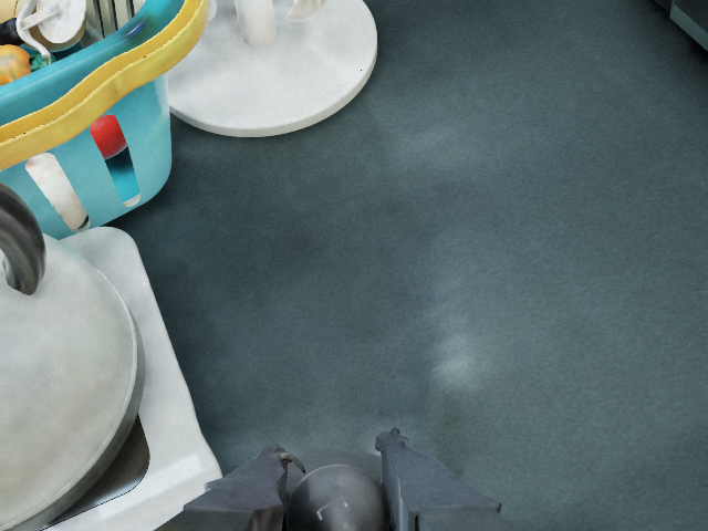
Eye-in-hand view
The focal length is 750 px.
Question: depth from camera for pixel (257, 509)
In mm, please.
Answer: around 121 mm

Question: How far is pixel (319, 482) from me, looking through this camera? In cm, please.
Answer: around 14.0 cm

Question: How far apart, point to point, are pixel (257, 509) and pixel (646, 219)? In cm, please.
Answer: around 31.5 cm

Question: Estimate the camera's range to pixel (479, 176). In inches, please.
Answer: around 15.8 in

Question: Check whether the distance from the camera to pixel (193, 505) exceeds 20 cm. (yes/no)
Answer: no

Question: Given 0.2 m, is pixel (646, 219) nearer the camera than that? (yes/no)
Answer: no

